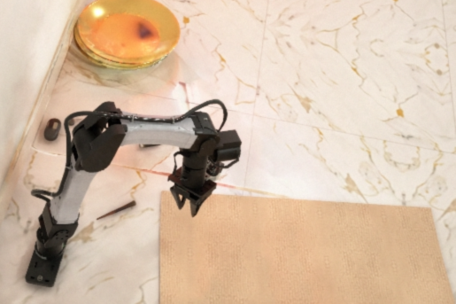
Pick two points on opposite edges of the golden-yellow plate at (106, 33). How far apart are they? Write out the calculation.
Physical size ≈ 31.2 cm
Opposite edges: (77, 29), (179, 29)
Apparent size = 179 - 77 = 102 px
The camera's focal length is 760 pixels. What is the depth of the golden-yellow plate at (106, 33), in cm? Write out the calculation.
Depth = focal length · physical size / apparent size = 760 · 31.2 / 102 = 232.5 cm
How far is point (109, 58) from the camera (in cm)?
224.4
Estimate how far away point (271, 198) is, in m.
2.029
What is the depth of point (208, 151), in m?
1.679
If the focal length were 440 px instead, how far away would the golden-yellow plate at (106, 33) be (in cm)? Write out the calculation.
Depth = focal length · physical size / apparent size = 440 · 31.2 / 102 = 134.6 cm
